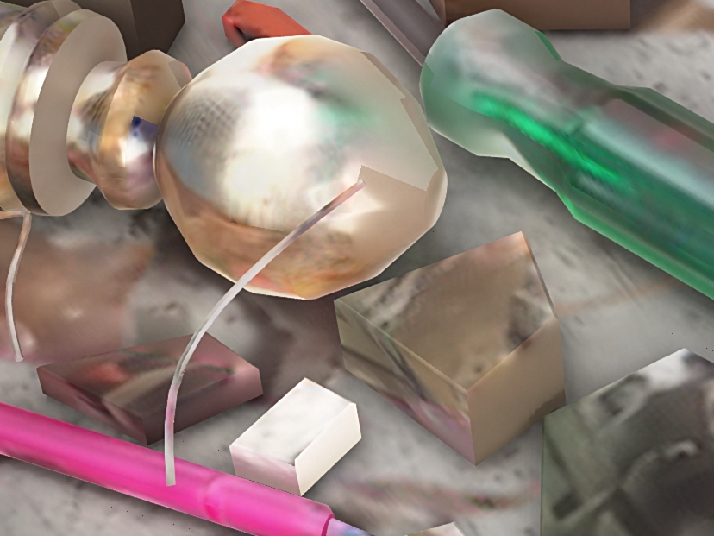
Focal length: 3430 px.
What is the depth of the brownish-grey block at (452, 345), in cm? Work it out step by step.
True size: about 3.3 cm
Edges: (423, 266), (492, 453)
Size in the image = sqrt((492 - 423)^2 + (453 - 266)^2) = 199 px
Distance from the camera = focal length * true size / size in the image = 3430 * 3.3 / 199 = 56.9 cm
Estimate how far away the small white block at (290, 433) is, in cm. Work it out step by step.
True size: about 1.4 cm
Edges: (268, 410), (326, 471)
Size in the image = sqrt((326 - 268)^2 + (471 - 410)^2) = 84 px
Distance from the camera = focal length * true size / size in the image = 3430 * 1.4 / 84 = 57.2 cm
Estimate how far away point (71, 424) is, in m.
0.57
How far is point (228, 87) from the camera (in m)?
0.56
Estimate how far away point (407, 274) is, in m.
0.56
